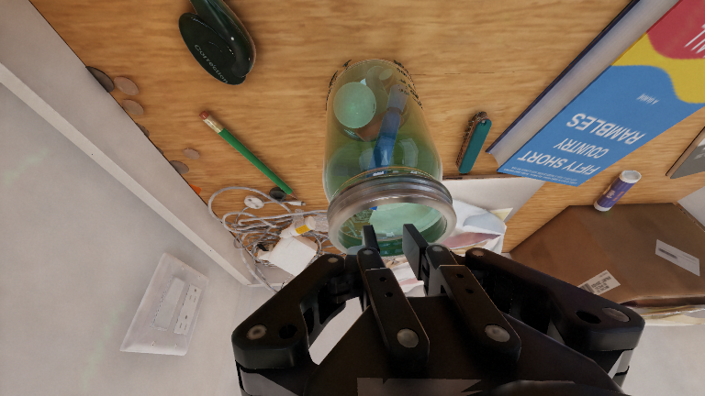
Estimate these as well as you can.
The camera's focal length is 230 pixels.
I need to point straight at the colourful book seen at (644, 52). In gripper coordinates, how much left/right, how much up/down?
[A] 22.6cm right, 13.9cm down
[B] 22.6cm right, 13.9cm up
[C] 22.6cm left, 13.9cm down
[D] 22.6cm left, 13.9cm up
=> [B] 22.6cm right, 13.9cm up
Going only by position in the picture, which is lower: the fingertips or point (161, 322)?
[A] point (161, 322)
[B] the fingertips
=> [A] point (161, 322)
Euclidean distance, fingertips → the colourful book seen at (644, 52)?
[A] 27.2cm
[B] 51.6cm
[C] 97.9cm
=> [A] 27.2cm
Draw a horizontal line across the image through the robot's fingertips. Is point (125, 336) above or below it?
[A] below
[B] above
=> [A] below
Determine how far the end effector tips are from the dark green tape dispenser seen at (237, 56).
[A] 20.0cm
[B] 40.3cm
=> [A] 20.0cm
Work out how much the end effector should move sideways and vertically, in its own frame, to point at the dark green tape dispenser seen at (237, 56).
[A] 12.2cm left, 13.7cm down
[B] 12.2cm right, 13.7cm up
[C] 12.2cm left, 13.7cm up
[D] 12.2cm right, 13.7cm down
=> [C] 12.2cm left, 13.7cm up
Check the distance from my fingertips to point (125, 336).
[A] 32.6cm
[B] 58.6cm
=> [A] 32.6cm
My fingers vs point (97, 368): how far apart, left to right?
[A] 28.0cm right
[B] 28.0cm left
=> [B] 28.0cm left
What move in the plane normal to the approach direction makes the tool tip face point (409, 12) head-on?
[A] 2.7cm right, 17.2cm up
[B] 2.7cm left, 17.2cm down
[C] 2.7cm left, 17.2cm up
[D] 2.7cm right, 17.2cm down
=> [A] 2.7cm right, 17.2cm up
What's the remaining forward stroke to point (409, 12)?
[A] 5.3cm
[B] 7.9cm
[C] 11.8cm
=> [B] 7.9cm
